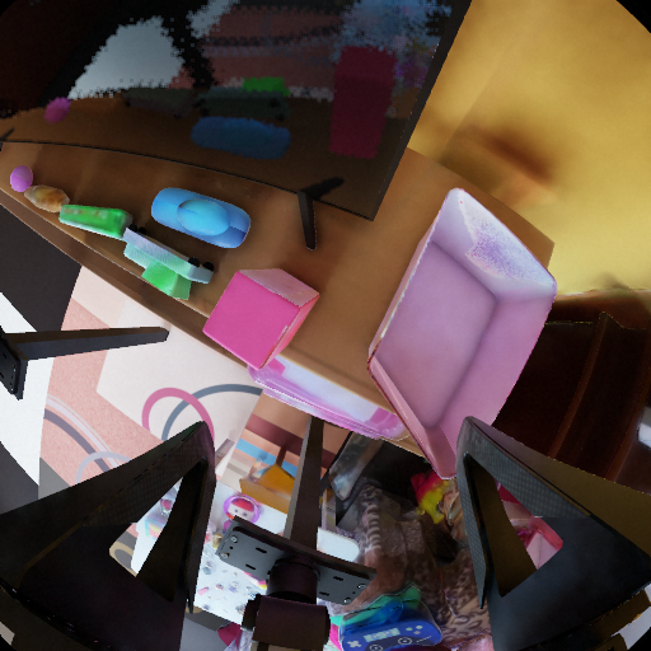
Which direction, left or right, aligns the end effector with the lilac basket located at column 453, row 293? right
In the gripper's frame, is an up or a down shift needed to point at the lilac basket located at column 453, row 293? down
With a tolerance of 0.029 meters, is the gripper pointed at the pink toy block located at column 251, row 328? no
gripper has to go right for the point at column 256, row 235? no
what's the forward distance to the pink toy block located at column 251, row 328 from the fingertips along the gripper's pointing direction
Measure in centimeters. ~13.2 centimeters
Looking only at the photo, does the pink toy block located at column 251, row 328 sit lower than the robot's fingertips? no
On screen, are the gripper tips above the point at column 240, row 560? yes
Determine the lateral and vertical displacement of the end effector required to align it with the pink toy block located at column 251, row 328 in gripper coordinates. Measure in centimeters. left 5.9 centimeters, down 2.2 centimeters
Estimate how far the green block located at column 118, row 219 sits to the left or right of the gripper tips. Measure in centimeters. left 25.7 centimeters
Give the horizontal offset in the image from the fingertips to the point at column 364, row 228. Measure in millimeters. right 39 millimeters
